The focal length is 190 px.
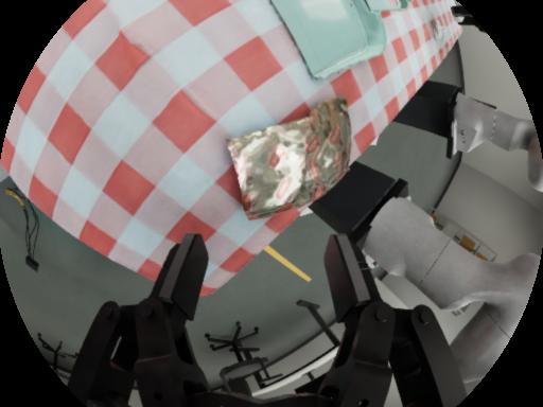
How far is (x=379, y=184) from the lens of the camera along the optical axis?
0.340 m

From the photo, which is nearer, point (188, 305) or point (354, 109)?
point (188, 305)

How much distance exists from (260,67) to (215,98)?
4.9cm

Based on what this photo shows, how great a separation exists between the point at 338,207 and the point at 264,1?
359mm

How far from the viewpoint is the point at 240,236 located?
217 mm

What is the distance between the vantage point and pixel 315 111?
0.158m

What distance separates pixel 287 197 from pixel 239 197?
5.0 centimetres

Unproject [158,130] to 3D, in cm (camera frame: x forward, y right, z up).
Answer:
(12.9, -9.3, 6.0)

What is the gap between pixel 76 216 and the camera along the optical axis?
0.118m

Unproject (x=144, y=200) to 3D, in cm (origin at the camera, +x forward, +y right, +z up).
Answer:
(14.8, -11.7, 0.2)

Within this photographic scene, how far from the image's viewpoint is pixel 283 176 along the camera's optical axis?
6.73 inches

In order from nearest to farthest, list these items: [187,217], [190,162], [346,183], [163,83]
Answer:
[163,83], [190,162], [187,217], [346,183]

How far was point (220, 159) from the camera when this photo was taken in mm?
165

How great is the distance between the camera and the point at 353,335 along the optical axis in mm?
54

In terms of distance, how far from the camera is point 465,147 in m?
0.370

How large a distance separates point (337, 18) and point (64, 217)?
0.361 metres
